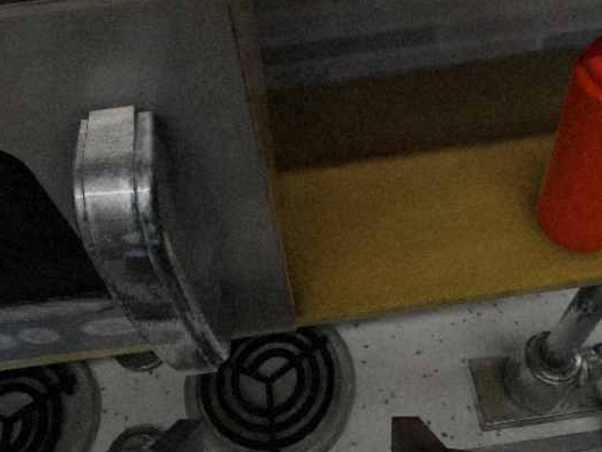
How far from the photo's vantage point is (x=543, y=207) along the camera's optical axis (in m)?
0.25

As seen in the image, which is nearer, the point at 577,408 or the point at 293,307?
the point at 293,307

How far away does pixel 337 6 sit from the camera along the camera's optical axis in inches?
11.30

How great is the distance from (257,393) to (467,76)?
0.29 metres

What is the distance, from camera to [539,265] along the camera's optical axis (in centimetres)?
25.5

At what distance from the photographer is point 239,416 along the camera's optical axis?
46.1 cm

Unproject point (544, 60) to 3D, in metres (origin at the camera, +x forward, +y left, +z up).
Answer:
(0.319, -0.130, 0.088)

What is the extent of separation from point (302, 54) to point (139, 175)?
19.6 centimetres

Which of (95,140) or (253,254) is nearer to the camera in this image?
(95,140)

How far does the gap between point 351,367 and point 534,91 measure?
0.26 metres

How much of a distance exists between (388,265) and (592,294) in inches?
5.53

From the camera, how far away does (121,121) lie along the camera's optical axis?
0.453 ft

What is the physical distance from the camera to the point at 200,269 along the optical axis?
0.21 metres

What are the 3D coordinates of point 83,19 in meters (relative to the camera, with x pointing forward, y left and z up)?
(0.120, 0.043, 0.041)

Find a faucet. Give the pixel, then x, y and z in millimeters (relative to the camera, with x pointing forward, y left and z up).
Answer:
[575, 323], at (351, -158, -56)

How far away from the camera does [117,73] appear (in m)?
0.13

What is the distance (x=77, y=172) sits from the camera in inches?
5.29

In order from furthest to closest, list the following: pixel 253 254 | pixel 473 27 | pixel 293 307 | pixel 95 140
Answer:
pixel 473 27
pixel 293 307
pixel 253 254
pixel 95 140
